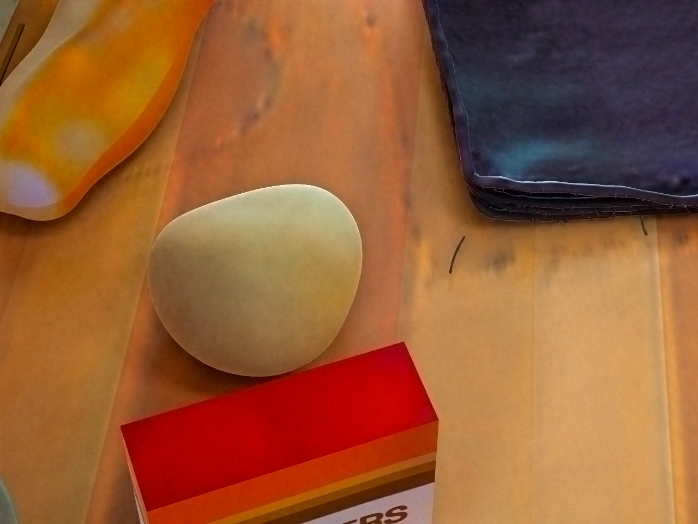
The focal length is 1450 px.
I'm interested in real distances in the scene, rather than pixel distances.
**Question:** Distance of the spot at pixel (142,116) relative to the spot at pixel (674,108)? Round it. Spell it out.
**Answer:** five inches

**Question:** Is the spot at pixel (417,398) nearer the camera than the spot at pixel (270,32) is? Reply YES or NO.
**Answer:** YES

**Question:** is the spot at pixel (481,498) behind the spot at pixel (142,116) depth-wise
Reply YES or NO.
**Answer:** NO

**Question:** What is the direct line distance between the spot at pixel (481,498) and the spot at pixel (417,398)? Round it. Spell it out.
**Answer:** three inches

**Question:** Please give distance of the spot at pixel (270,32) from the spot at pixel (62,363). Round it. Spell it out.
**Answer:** five inches

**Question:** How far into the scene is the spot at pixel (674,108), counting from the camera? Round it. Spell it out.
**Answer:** fourteen inches

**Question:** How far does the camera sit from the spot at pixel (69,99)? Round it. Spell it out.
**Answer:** thirteen inches

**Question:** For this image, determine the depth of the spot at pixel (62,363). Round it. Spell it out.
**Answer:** thirteen inches

